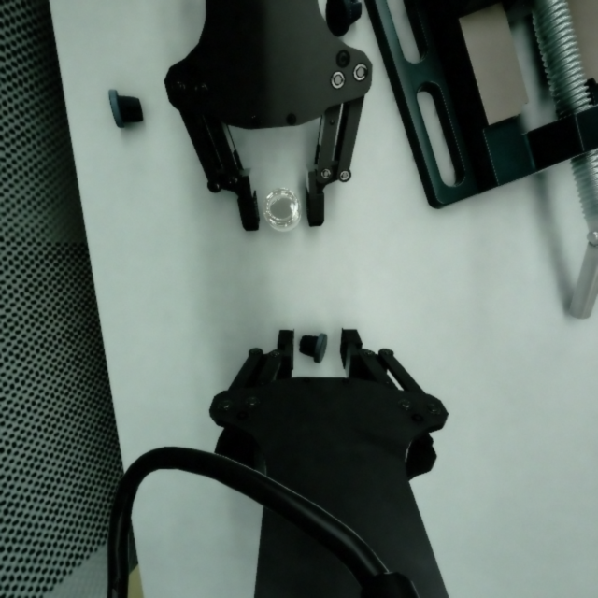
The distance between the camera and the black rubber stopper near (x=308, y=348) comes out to 192 millimetres.
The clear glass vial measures 20 millimetres across.
